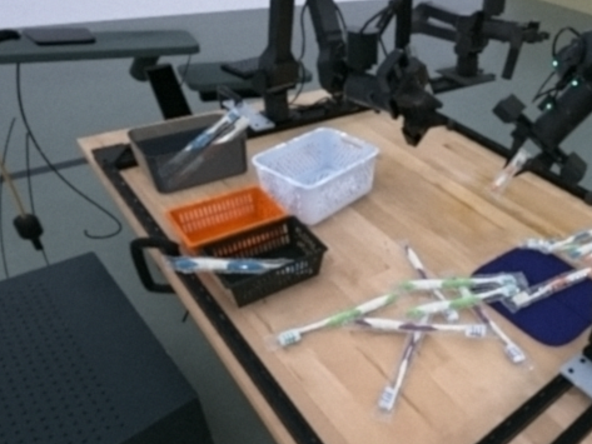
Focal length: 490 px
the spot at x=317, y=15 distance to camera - 0.94m.
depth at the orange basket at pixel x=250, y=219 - 0.92m.
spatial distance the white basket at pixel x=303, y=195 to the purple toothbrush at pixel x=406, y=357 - 0.35m.
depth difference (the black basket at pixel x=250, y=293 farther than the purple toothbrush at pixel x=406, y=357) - 0.12m.
